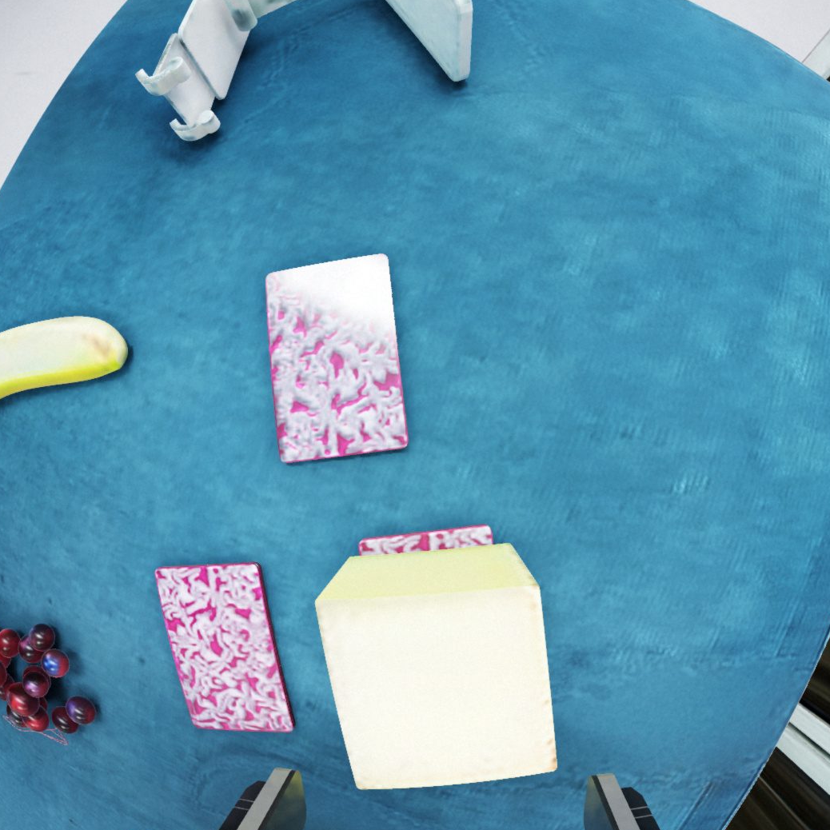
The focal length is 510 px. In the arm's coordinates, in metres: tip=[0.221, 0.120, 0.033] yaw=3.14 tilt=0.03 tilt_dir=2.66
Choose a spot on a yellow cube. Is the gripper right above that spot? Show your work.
Yellow cube: pixel (416, 658)
Spot straight below the gripper: (444, 757)
Gap right in the picture ~ -0.009 m
Gap up in the picture ~ 0.039 m
Picture right, in the arm's axes = (cos(yaw), sin(yaw)) = (cos(3.14), sin(3.14)) = (-1.000, 0.002)
Picture up, in the arm's axes = (-sin(yaw), cos(yaw)) = (-0.002, -1.000)
Move = gap right * picture right + gap up * picture up = -0.009 * (-1.000, 0.002) + 0.039 * (-0.002, -1.000) = (0.009, -0.039) m
Goal = tip + move = (0.221, 0.120) + (0.009, -0.039) = (0.230, 0.081) m
Distance to move = sqrt(0.009**2 + (-0.039)**2) = 0.040 m
Lined up (within 0.02 m)? 0.040 >= 0.02, so no
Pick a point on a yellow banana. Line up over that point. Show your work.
Yellow banana: pixel (61, 354)
Spot straight below the gripper: (444, 757)
Gap right in the picture ~ -0.193 m
Gap up in the picture ~ 0.151 m
Picture right, in the arm's axes = (cos(yaw), sin(yaw)) = (cos(3.14), sin(3.14)) = (-1.000, 0.002)
Picture up, in the arm's axes = (-sin(yaw), cos(yaw)) = (-0.002, -1.000)
Move = gap right * picture right + gap up * picture up = -0.193 * (-1.000, 0.002) + 0.151 * (-0.002, -1.000) = (0.193, -0.151) m
Goal = tip + move = (0.221, 0.120) + (0.193, -0.151) = (0.414, -0.031) m
Distance to move = sqrt(0.193**2 + (-0.151)**2) = 0.245 m
Lined up before moving (within 0.02 m)? 0.245 >= 0.02, so no
